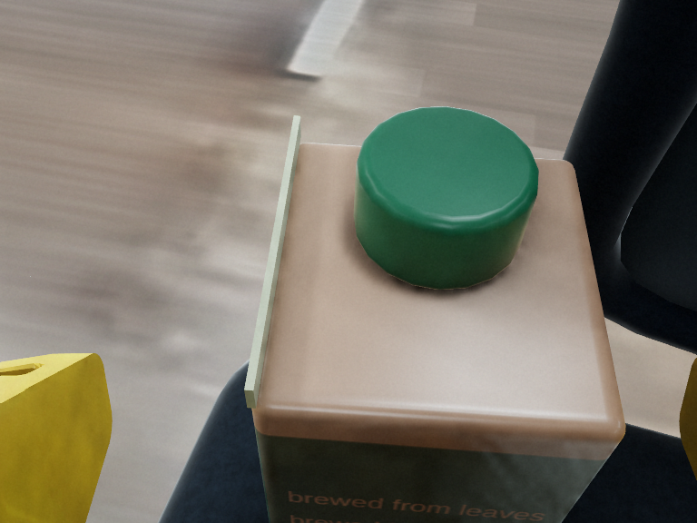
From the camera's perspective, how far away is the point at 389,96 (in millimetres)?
1060

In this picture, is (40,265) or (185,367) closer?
(185,367)

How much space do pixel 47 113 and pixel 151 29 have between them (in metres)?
0.243

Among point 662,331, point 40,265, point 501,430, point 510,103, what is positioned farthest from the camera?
point 510,103

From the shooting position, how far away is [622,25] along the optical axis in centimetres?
17.0

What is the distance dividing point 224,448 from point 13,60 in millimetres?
1066

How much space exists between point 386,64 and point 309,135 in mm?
206

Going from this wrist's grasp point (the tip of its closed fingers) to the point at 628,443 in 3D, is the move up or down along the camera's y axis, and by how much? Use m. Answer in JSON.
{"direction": "down", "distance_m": 0.035}

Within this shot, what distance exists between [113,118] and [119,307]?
336mm

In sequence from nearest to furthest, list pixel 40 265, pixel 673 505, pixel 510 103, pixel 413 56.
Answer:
pixel 673 505
pixel 40 265
pixel 510 103
pixel 413 56

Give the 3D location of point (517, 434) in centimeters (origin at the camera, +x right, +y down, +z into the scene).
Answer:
(1.9, 2.0, 8.1)

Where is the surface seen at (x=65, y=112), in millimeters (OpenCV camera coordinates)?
(-401, -212, 1015)

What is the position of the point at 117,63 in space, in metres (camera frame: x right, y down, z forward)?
(-0.353, -0.303, 1.093)

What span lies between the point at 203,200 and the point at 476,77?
471mm

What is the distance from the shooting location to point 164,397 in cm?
73.2

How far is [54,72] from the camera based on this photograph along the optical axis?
107.3cm

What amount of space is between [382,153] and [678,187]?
0.175 meters

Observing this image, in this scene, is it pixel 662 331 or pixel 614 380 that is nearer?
pixel 614 380

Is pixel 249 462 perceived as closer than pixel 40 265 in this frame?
Yes

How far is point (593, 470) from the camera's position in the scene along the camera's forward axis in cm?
8.7

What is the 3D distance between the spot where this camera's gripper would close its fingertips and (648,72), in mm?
113

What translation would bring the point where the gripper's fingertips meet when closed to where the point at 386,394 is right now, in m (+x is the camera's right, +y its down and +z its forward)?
(-0.002, -0.003, -0.020)

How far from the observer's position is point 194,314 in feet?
2.621

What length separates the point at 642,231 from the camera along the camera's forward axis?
265mm

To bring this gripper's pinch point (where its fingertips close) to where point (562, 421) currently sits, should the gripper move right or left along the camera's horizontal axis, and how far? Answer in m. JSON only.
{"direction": "right", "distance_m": 0.018}

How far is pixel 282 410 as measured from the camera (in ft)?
0.266

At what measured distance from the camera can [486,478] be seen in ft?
0.297
